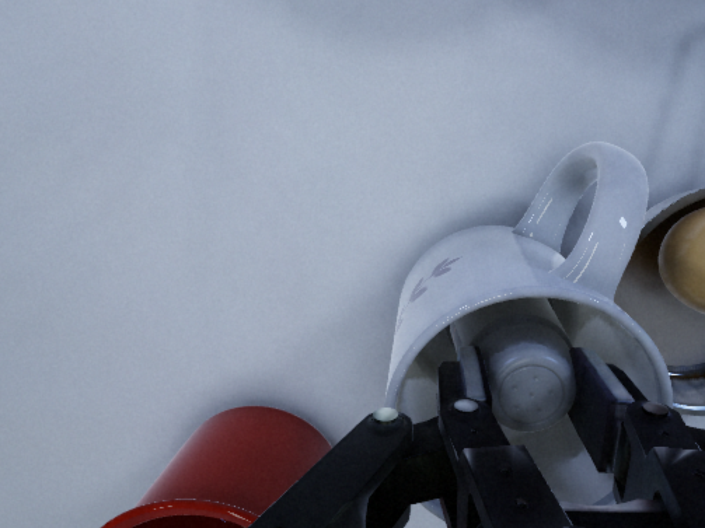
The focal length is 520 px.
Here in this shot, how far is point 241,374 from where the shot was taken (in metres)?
0.252

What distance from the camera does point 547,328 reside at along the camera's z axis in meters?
0.154

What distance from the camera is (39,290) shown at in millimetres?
255

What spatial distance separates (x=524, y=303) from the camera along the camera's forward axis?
16.7 centimetres

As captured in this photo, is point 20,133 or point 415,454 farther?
point 20,133

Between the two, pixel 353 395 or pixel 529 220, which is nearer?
pixel 529 220

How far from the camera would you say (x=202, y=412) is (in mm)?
260

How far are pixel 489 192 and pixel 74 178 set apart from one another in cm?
17.4

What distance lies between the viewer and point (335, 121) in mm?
219

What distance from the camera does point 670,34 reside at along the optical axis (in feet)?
0.632

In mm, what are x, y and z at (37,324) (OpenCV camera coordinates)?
(-143, 29, 259)

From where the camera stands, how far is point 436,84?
0.688ft

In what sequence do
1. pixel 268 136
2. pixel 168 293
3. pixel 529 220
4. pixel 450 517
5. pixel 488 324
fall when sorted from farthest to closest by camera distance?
pixel 168 293, pixel 268 136, pixel 529 220, pixel 488 324, pixel 450 517

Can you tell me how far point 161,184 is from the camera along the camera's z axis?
235 mm

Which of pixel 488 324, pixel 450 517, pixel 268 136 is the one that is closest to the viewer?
pixel 450 517

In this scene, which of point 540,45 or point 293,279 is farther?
point 293,279

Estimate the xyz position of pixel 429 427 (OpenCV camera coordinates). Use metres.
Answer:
(0.018, 0.039, 0.117)

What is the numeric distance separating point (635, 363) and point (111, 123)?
21.9 cm

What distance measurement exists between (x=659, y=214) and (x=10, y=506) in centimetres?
34.6

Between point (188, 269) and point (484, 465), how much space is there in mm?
185

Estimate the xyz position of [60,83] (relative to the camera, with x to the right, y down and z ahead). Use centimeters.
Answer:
(-11.2, -7.0, 23.1)

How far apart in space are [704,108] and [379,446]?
19.2 cm
